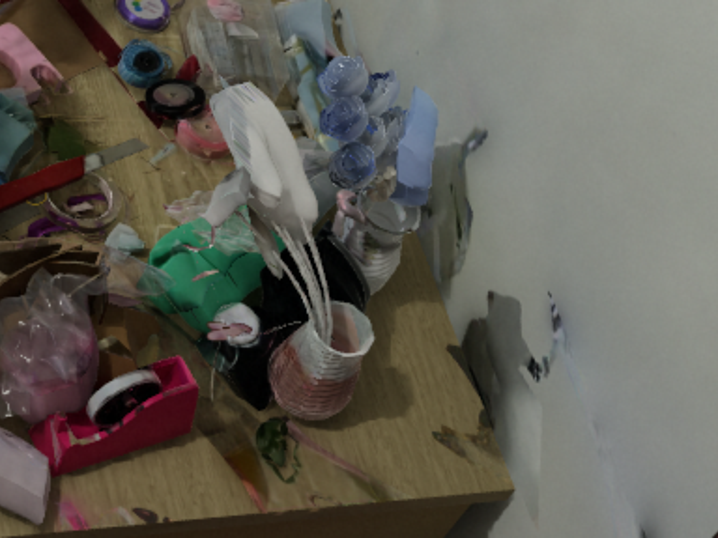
(1) how far away is the hot pink tape holder at (152, 426) from the camera in this shot
In metres, please. Leave out the unit.
Solution: 1.85
(2) Is it the pink tape dispenser at (28, 60) or the clear bag at (42, 337) that's closer to the camera?
Solution: clear bag
(3) How far away from the viewer does the surface at (251, 281) sit (metres)? Leave out the unit.
Solution: 2.00
(4) How far does the blue rose bouquet at (386, 150) lie from the point of view of this shot (metres)? Leave out the unit.
Solution: 1.97
